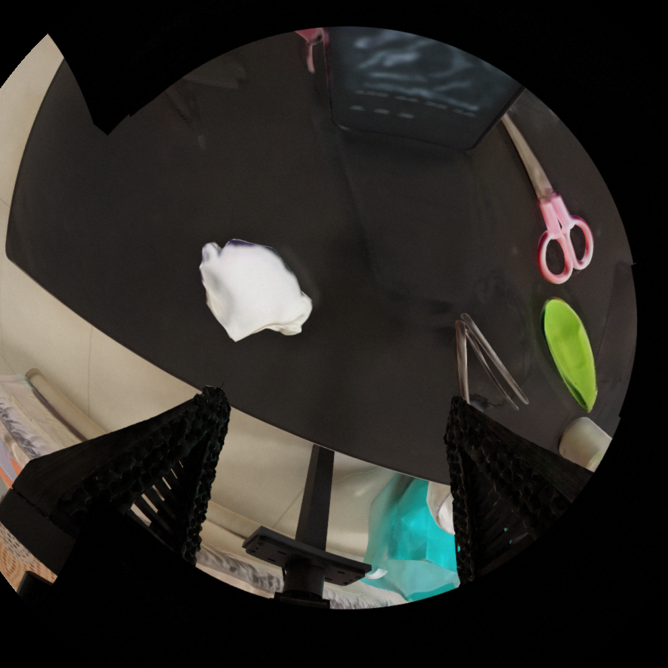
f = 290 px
Which is nearest the camera out of the pink-handled scissors at column 538, row 183 and the surface at column 462, row 579?
A. the pink-handled scissors at column 538, row 183
B. the surface at column 462, row 579
B.

What distance is the crumpled white tissue at column 264, row 283 from the camera at?
A. 0.237 m
B. 0.726 m
C. 0.136 m
D. 0.415 m
C.

What's the camera's distance to the surface at column 371, row 25?
0.008 m

What's the camera's distance to the surface at column 167, row 453?
A. 0.042 m
B. 0.064 m
B.

Going by depth from the camera, is the surface at column 517, row 135 the nearer one relative to the surface at column 469, row 568?
A. No
B. Yes
A.

How far back from the lens is the surface at column 452, row 148?
A. 0.237 m
B. 0.452 m
C. 0.859 m
D. 0.125 m
D.

Let me know the depth of the surface at column 328, row 461.
A. 0.083 m
B. 0.314 m
C. 0.611 m
D. 0.162 m
C.

Please determine how far apart the pink-handled scissors at column 538, row 183 and the crumpled white tissue at column 264, row 283 are.
A. 0.173 m
B. 0.103 m
A.

